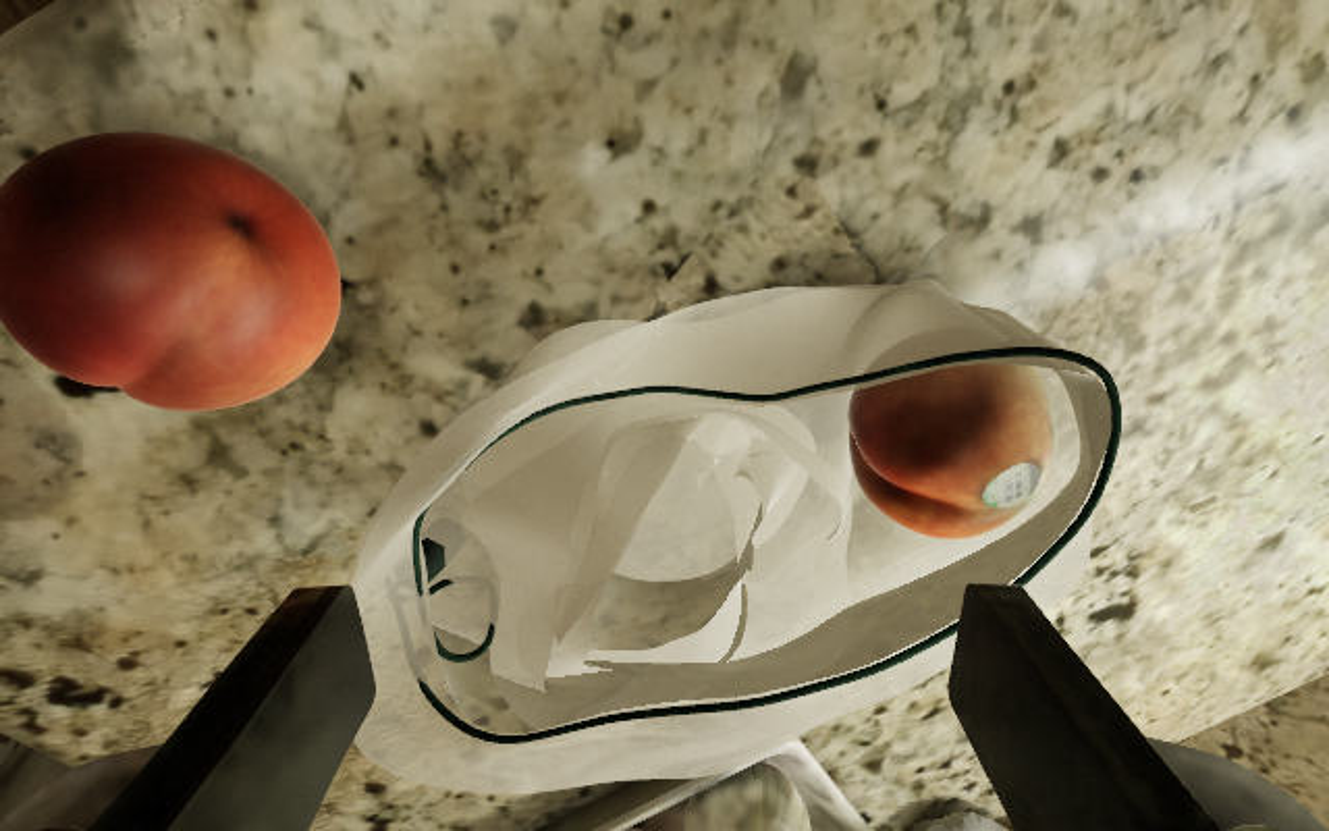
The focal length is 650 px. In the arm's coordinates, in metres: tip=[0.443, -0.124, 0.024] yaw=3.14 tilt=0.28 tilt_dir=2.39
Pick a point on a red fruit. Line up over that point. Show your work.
Red fruit: pixel (256, 287)
Spot straight below the gripper: (594, 343)
Error right in the image ≈ -0.073 m
Error up in the image ≈ 0.032 m
Image right, in the arm's axes = (cos(yaw), sin(yaw)) = (cos(3.14), sin(3.14)) = (-1.000, 0.002)
Image up, in the arm's axes = (-sin(yaw), cos(yaw)) = (-0.002, -1.000)
Move = error right × image right + error up × image up = -0.073 × (-1.000, 0.002) + 0.032 × (-0.002, -1.000) = (0.073, -0.032) m
Target = tip + move = (0.443, -0.124) + (0.073, -0.032) = (0.516, -0.156) m
Length of the move = √(0.073² + (-0.032)²) = 0.080 m
Lined up already (within 0.02 m)? 0.080 ≥ 0.02, so no
